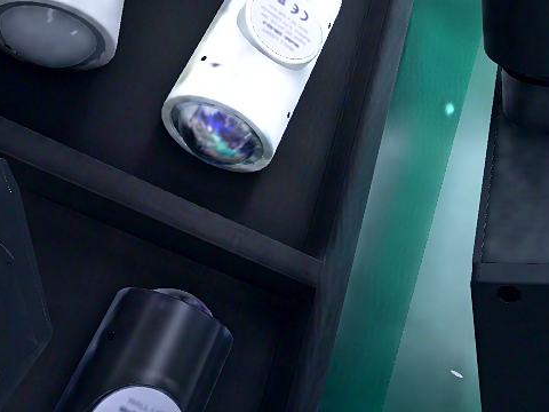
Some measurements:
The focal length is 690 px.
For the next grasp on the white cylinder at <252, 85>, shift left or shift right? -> Left.
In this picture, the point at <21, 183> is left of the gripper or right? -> Left.
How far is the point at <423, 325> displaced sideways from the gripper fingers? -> Right: 3.3 cm.
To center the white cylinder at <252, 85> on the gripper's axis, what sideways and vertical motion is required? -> Left: 4.9 cm and down: 3.6 cm.
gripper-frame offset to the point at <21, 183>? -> Left: 13.9 cm, down: 6.8 cm and forward: 18.1 cm.
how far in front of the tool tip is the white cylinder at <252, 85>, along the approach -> Roughly 21.4 cm.
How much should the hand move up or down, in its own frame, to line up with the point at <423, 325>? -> Down: 17.8 cm.
